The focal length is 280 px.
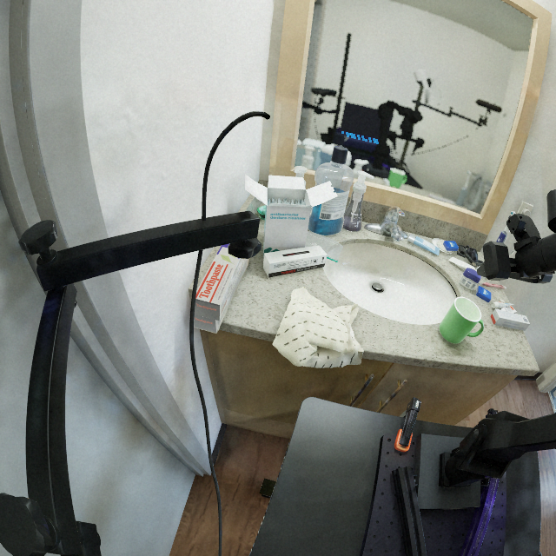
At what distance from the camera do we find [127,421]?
425 millimetres

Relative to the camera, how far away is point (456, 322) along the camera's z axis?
19.97 inches

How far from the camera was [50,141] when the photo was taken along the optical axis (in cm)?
14.2

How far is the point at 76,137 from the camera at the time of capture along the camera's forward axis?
16.7cm

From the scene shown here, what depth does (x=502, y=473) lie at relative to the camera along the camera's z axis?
23.9 centimetres

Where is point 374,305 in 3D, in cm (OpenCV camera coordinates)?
(29.5, 8.3, 80.4)

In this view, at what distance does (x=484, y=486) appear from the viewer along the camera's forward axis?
0.295 metres

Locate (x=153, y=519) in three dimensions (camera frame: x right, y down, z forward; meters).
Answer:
(-0.363, 0.703, 0.528)

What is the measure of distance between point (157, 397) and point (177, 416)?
0.141 m

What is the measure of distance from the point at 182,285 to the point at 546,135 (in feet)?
4.024

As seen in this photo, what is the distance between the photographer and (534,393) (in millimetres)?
1260

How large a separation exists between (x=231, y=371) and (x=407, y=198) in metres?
0.776

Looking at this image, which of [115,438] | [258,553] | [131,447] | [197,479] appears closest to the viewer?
[258,553]

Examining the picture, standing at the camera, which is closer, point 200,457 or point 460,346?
point 460,346

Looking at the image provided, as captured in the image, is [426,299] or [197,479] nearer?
[426,299]

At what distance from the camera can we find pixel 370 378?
569 mm

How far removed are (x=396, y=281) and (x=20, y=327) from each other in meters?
0.983
